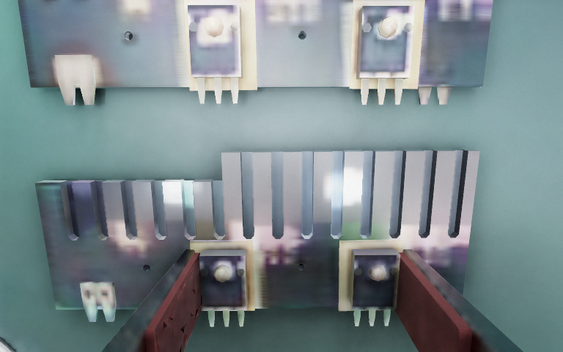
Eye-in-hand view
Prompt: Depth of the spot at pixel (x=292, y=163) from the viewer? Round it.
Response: About 11 centimetres.

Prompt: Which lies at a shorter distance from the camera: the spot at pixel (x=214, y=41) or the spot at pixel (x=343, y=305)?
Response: The spot at pixel (x=214, y=41).

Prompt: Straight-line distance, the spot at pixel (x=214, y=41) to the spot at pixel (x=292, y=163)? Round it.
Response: About 5 centimetres.

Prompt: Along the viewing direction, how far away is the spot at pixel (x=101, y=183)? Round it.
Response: About 11 centimetres.

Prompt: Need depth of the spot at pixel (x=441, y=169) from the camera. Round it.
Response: About 11 centimetres.

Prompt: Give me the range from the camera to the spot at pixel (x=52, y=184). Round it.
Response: About 11 centimetres.

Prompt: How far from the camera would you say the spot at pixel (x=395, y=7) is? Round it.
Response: About 10 centimetres.

